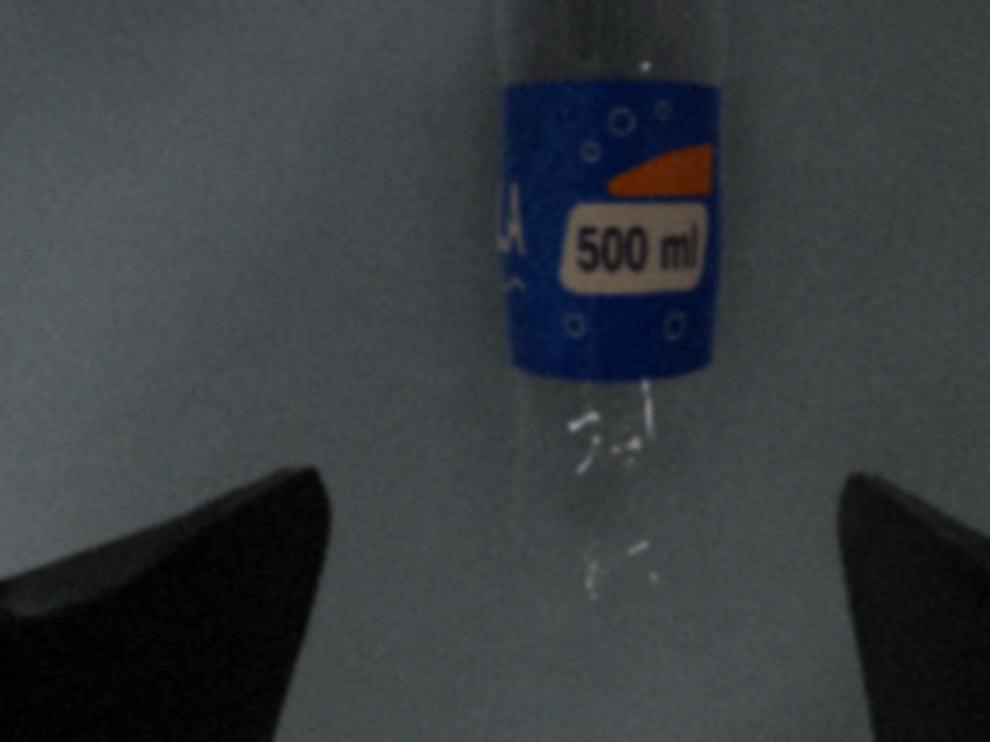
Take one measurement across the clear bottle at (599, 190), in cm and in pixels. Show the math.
Physical span: about 5.6 cm
Edges: (501, 190), (724, 190)
Span in pixels = 724 - 501 = 223 px
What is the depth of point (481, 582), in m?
0.274
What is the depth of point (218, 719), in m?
0.100
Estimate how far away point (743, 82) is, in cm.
26.6
